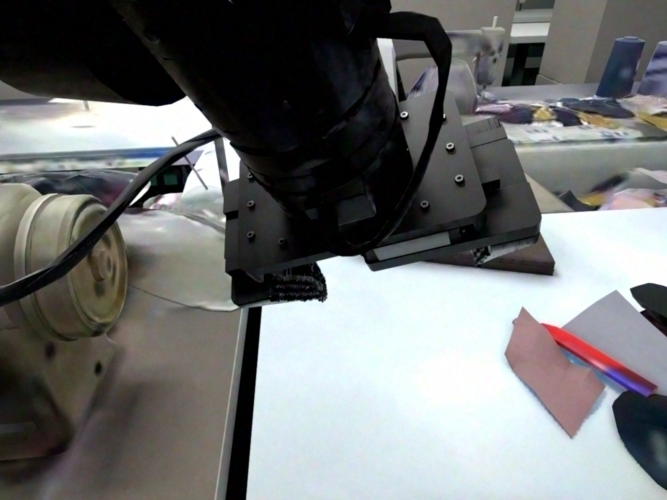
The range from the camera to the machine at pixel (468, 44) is 48.3 inches.
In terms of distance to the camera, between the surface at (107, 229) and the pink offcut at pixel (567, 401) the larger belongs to the pink offcut at pixel (567, 401).
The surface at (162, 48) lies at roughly 3.9 inches from the camera.
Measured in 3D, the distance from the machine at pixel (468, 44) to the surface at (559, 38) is 28.6 inches.
